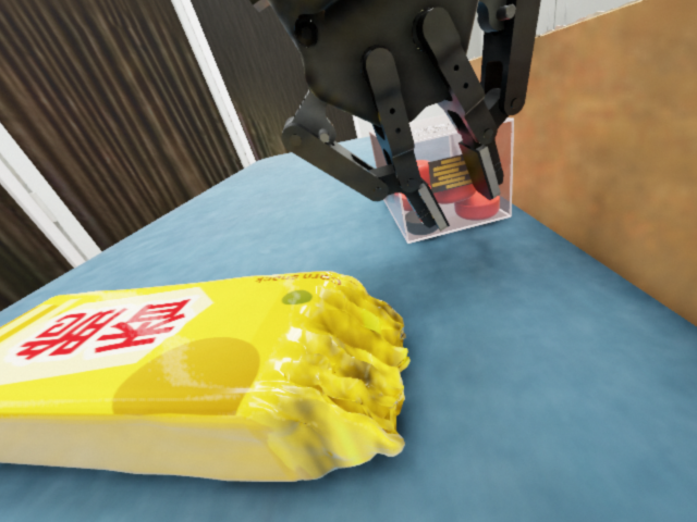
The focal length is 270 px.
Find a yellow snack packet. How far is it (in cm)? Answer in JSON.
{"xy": [187, 351], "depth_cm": 8.4}
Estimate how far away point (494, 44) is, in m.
0.13
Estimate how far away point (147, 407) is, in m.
0.07
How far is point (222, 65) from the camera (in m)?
0.73
